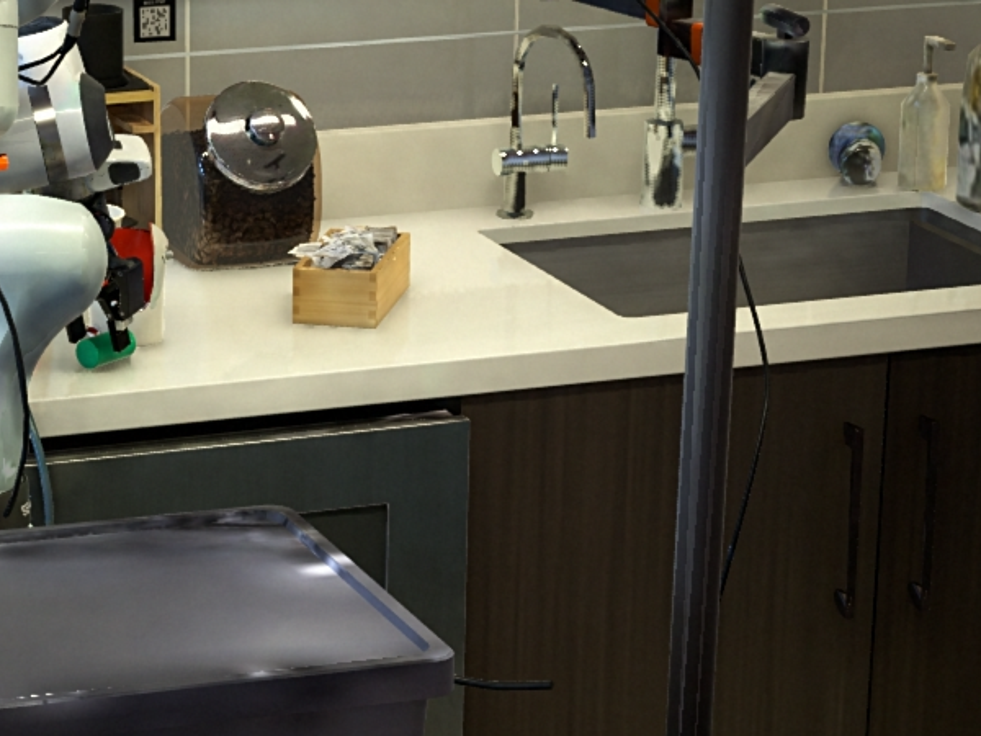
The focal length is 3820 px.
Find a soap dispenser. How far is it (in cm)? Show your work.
Position in the image: (919, 128)
Edge pixels: (920, 191), (930, 36)
Span in pixels = sqrt((930 - 920)^2 + (191 - 36)^2) = 155 px
Real span ≈ 18.5 cm
Distance = focal length * real span / span in pixels = 3820 * 18.5 / 155 = 455.9 cm
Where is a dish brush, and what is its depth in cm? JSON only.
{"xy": [855, 141], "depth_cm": 460.2}
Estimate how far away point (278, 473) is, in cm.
382.7
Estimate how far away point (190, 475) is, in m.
3.796
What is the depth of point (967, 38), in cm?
468.1
